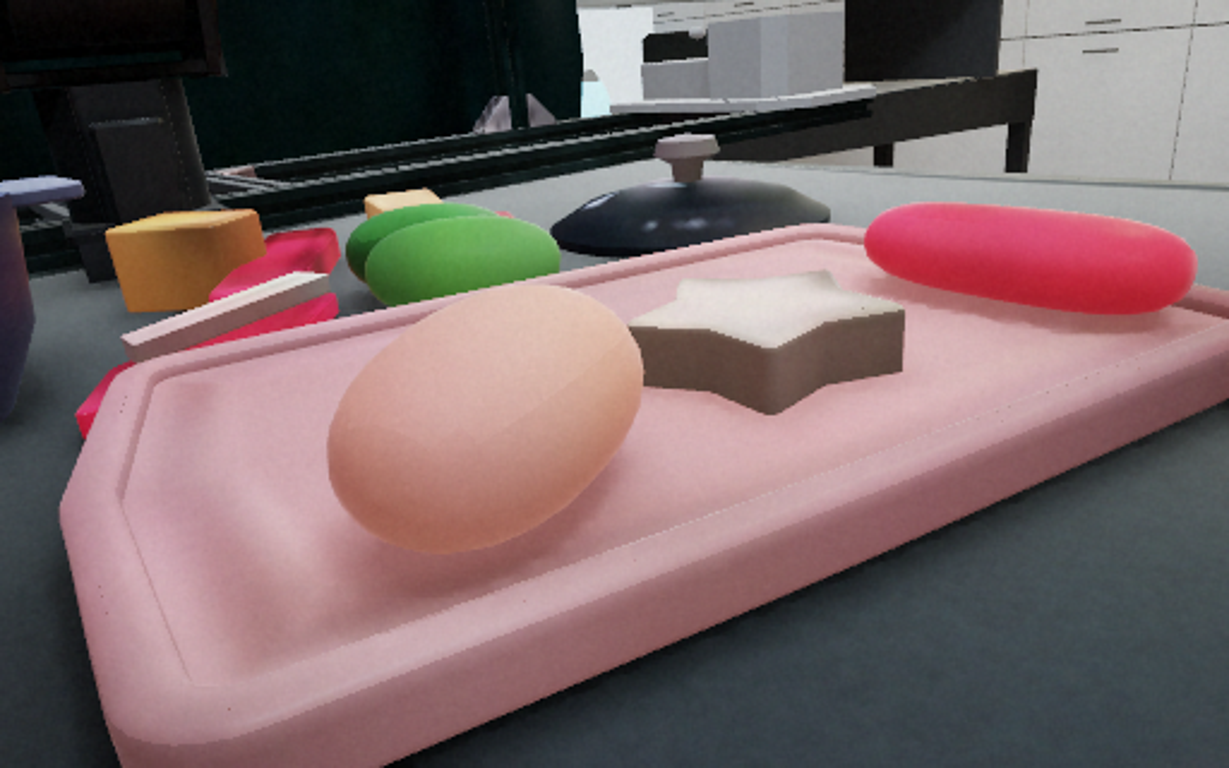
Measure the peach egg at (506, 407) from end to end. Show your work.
Physical span ~ 4.8 cm
Opposite edges: (335, 494), (635, 343)
Span in pixels = sqrt((635 - 335)**2 + (494 - 343)**2) = 336 px
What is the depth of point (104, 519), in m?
0.129
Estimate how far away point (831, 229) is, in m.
0.282
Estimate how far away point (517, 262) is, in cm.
25.1
